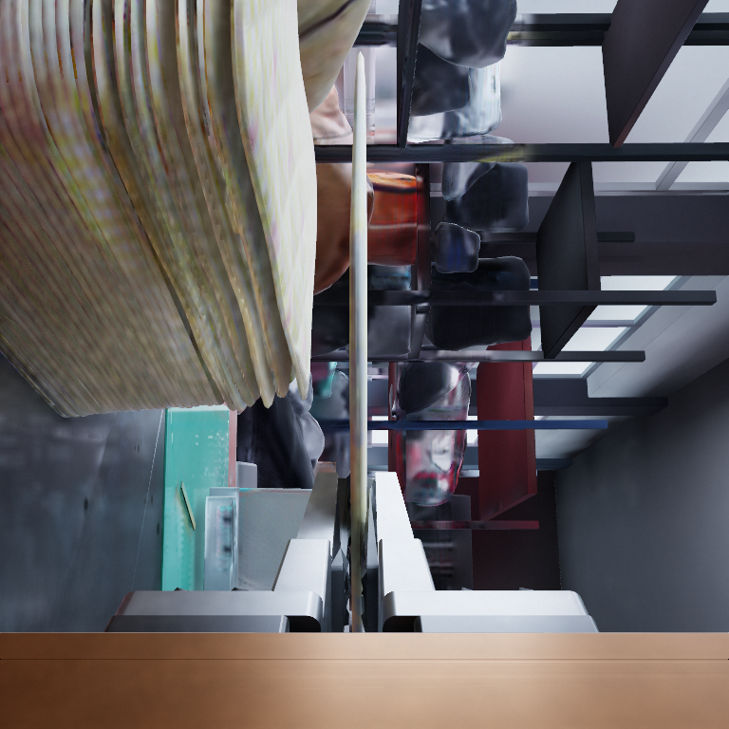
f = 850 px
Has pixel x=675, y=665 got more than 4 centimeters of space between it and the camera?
yes
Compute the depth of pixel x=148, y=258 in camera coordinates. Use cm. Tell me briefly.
In camera coordinates, pixel x=148, y=258 has a depth of 30.9 centimeters.
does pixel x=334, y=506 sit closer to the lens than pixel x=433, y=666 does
no
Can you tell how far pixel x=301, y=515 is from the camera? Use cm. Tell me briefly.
From where the picture was taken, pixel x=301, y=515 is about 96.5 centimeters away.
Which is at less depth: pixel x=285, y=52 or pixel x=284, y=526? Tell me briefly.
Of pixel x=285, y=52 and pixel x=284, y=526, the shallower in depth is pixel x=285, y=52.
